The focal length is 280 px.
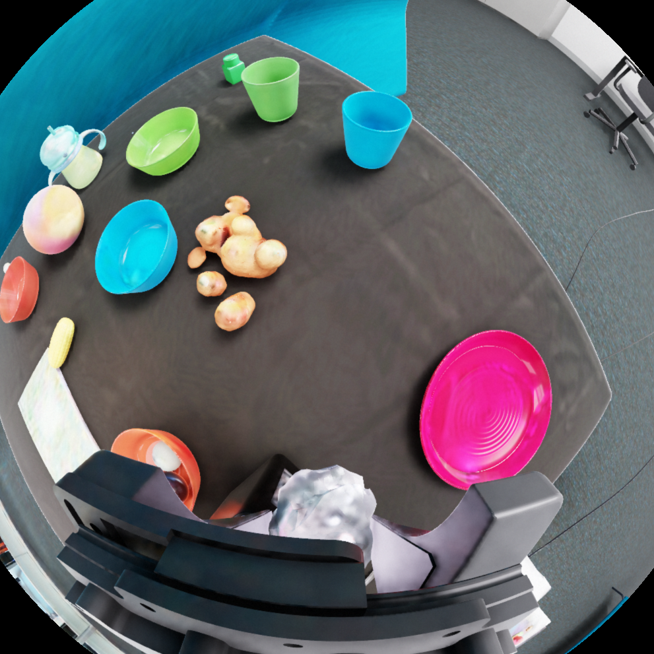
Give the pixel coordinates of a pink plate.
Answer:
[484,408]

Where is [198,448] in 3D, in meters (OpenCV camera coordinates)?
(-0.148, 0.139, 0.275)

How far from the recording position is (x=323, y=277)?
296mm

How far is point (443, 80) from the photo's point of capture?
3.288 ft

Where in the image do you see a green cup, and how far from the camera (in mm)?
(270, 79), 281 mm

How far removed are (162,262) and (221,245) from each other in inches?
2.71

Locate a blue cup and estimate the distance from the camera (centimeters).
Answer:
[363, 116], 27.2 centimeters

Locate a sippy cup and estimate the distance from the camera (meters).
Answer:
[80,166], 0.274 meters

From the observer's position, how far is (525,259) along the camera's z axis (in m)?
0.301

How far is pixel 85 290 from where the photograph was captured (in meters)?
0.296

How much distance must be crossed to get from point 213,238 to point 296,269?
0.314 feet

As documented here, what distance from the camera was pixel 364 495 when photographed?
0.382 feet

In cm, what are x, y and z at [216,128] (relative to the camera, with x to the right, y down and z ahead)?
(-16.8, -30.0, 32.3)

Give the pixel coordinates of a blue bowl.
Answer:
[134,259]

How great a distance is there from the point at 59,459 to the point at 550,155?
6.969 feet

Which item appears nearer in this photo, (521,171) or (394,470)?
(394,470)

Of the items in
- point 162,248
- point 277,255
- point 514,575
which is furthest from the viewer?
point 162,248

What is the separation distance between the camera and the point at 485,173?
92.6cm

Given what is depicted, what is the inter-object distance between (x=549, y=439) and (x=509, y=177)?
1.166 meters

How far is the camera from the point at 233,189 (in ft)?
1.015

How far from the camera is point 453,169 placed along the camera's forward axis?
0.314 metres

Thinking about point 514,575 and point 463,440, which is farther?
point 463,440
